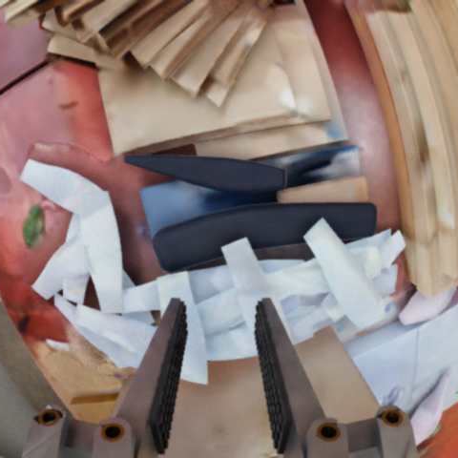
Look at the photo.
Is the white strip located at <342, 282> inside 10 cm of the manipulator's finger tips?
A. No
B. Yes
B. Yes
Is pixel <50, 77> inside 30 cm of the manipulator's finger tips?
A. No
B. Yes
B. Yes
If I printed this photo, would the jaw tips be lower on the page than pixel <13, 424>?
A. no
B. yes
A. no
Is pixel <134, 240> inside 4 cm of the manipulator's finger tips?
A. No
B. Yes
A. No
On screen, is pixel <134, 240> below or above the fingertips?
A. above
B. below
A. above
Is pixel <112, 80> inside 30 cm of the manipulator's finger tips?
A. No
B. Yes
B. Yes
